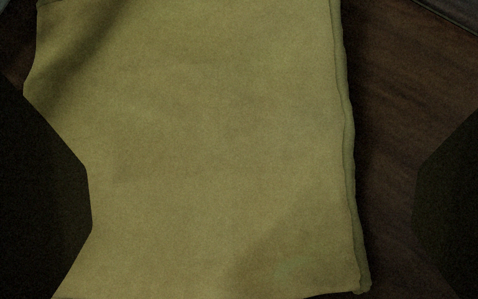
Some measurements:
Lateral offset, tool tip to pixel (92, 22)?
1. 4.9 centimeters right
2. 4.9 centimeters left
2.

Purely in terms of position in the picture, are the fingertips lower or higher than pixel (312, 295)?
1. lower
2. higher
2.

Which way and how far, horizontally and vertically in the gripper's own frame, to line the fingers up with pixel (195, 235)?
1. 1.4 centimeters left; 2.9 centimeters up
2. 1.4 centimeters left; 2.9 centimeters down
2.

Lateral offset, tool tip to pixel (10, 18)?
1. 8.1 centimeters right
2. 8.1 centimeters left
2.

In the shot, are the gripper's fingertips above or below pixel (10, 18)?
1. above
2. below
2.

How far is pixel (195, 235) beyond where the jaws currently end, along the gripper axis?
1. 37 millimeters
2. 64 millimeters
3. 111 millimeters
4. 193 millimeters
1.

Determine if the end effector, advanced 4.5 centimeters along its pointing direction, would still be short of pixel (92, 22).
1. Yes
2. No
1.

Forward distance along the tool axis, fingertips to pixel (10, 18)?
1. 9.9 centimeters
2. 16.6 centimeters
1.

